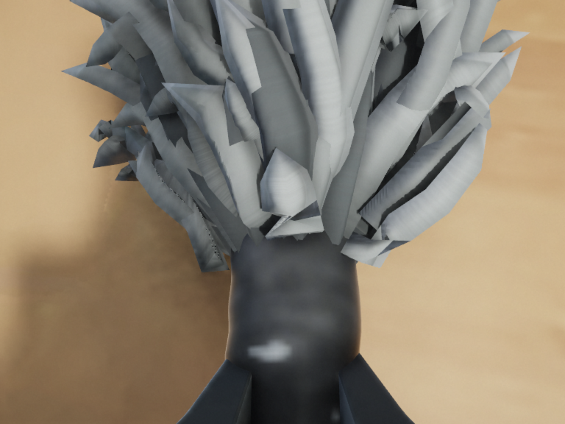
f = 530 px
the camera and point 240,26 more than 15 cm apart? -> nope
Identify the one closer to the camera: point 525,334 or point 99,20. -> point 525,334
Would you say point 234,48 lies more than 3.9 cm from where the camera is? -> yep
Using depth, how far is point 175,394 from point 240,26 (centimetres)? -> 13.9
How distant is point 99,20 from point 557,157 (centimetres)? -> 20.5
closer to camera: point 557,157 or point 175,394? -> point 175,394
From the camera, how far is point 469,199 (centimetres)? -> 20.3
